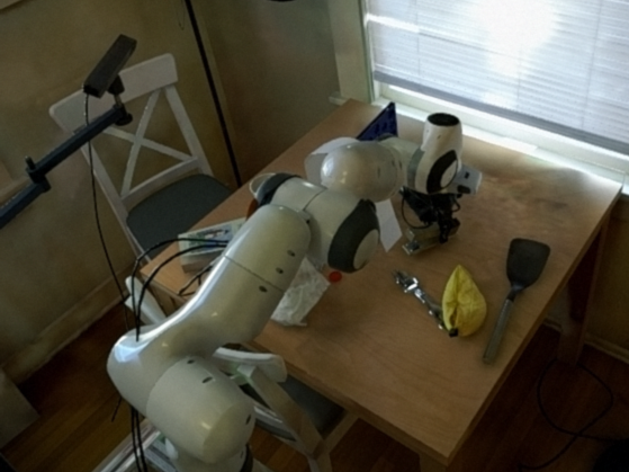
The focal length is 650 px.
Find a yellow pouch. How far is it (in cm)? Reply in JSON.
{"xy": [459, 303], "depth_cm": 139.7}
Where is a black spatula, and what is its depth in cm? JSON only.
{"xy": [523, 272], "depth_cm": 149.6}
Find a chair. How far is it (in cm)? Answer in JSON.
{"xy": [200, 190], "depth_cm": 226.6}
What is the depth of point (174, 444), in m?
0.868
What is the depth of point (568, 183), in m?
1.732
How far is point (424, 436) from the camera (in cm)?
123.9
